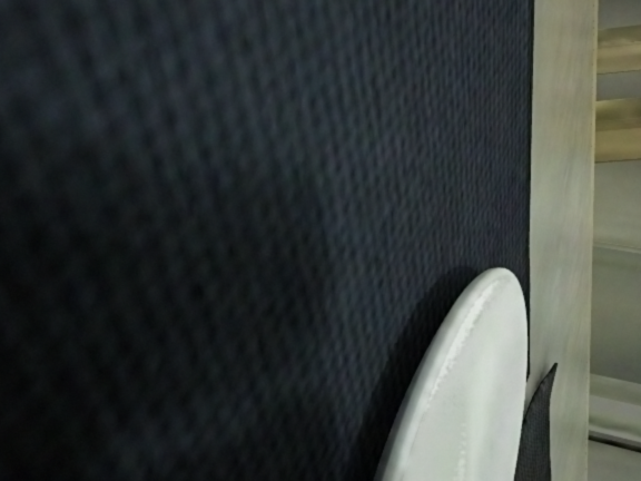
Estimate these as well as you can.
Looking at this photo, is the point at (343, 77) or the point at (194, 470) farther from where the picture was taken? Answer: Farther: the point at (343, 77)
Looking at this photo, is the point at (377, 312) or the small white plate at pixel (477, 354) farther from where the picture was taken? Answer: Farther: the small white plate at pixel (477, 354)
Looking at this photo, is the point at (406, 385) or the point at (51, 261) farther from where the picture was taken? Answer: Farther: the point at (406, 385)
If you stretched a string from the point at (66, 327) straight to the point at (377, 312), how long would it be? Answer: roughly 88 millimetres
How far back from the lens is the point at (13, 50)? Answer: Around 68 millimetres.
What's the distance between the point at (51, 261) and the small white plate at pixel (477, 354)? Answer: It's about 159 millimetres.
